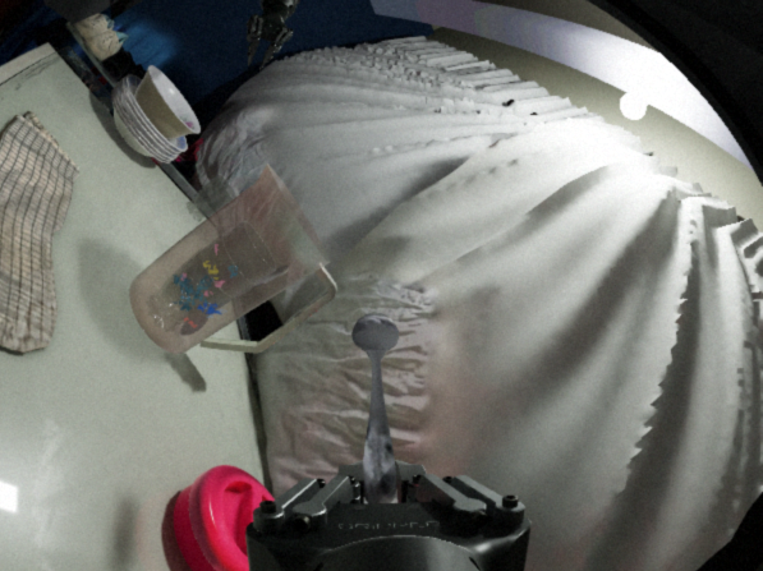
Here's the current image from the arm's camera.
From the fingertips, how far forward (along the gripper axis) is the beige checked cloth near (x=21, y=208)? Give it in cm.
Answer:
3.3cm
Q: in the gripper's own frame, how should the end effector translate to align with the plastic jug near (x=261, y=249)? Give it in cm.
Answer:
11.7cm left, 17.2cm up
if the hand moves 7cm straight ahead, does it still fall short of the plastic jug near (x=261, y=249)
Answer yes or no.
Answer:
Yes
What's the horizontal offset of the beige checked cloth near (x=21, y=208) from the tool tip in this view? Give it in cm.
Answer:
36.0cm left
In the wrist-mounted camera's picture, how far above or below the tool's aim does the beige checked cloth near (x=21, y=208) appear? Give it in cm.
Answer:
20.1cm up
